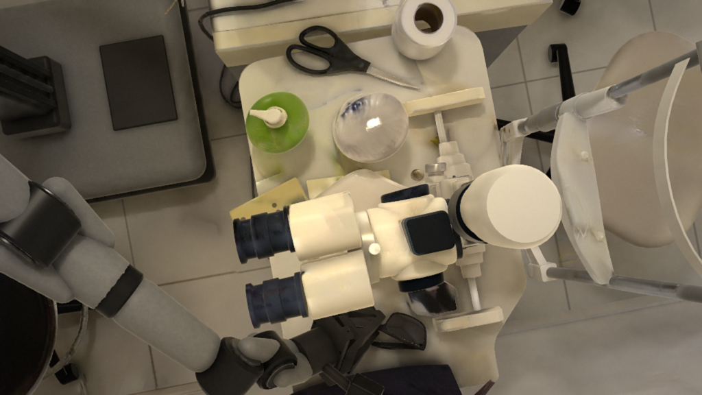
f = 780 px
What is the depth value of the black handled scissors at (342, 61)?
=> Around 1.139 m.
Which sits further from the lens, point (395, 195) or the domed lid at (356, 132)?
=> The domed lid at (356, 132).
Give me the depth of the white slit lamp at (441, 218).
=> Around 0.687 m.
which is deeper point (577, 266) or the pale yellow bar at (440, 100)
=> Point (577, 266).
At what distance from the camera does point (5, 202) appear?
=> Around 0.785 m.
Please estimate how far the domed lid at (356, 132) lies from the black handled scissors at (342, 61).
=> Around 0.149 m.
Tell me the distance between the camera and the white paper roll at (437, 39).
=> Around 1.050 m.
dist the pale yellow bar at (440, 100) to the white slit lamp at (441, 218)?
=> Around 0.446 m.
